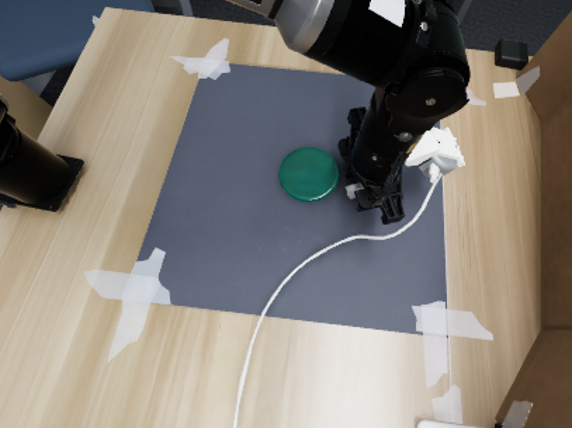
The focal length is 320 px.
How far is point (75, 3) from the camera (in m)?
0.975
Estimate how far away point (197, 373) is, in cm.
36.8
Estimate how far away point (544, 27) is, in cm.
163.6
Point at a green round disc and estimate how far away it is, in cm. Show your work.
Pixel: (305, 170)
Edge pixels: (278, 174), (338, 174)
Size in the image = 338 - 278 = 60 px
True size ≈ 8.7 cm
Depth = focal length · true size / size in the image = 320 · 8.7 / 60 = 46.4 cm
